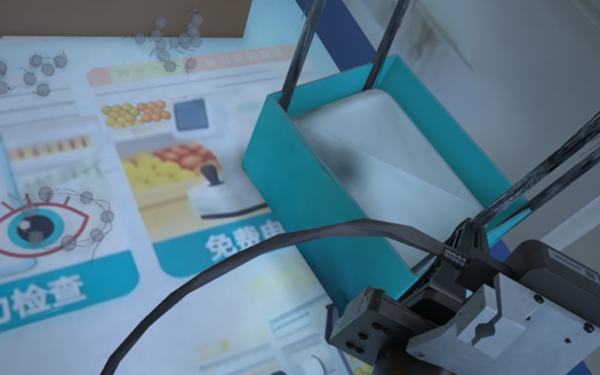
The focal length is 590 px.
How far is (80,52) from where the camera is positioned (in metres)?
0.604

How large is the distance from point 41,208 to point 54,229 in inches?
0.91

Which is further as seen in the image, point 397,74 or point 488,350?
point 397,74

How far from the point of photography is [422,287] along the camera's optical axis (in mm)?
309

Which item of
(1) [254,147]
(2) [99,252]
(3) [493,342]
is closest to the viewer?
(3) [493,342]

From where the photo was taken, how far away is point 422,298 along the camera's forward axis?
301mm

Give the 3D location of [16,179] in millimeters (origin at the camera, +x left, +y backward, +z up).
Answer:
(248, -505, 7)

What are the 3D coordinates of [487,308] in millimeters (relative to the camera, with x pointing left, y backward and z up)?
(-71, -221, -46)

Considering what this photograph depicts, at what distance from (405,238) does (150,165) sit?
356 millimetres

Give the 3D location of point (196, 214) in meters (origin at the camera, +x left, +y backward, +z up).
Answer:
(0.096, -0.542, -0.025)

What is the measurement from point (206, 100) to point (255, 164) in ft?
0.358

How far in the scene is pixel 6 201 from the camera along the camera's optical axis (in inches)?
19.37

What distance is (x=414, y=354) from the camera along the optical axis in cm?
28.5

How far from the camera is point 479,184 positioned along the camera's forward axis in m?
0.554

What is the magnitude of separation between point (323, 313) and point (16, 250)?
0.266 m

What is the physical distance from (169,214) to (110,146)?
90mm

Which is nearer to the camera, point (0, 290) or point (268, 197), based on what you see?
point (0, 290)

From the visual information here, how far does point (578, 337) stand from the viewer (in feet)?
0.807

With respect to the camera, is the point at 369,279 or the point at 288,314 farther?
the point at 288,314

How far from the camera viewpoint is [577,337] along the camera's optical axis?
0.246 metres

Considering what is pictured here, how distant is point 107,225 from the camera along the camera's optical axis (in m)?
0.508

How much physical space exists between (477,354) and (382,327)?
0.051 m

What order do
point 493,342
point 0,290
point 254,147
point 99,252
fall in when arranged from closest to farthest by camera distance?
1. point 493,342
2. point 0,290
3. point 99,252
4. point 254,147
